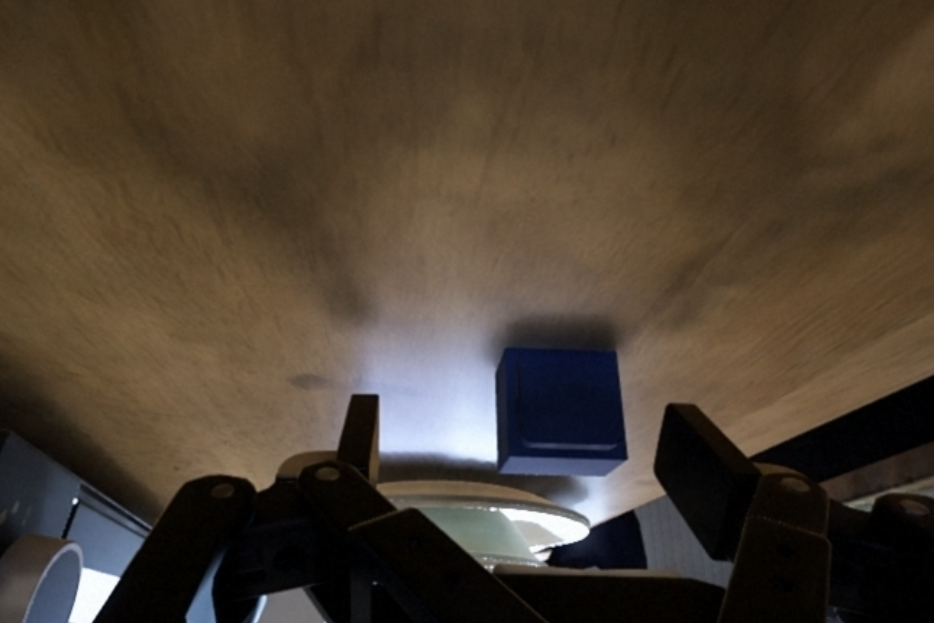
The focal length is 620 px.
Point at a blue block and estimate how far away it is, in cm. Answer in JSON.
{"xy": [537, 432], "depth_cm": 15.9}
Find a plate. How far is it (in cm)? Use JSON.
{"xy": [432, 491], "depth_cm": 29.1}
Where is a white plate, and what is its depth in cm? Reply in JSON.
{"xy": [552, 523], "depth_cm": 36.7}
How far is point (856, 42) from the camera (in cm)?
8.3
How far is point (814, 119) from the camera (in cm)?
9.6
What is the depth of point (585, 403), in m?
0.16
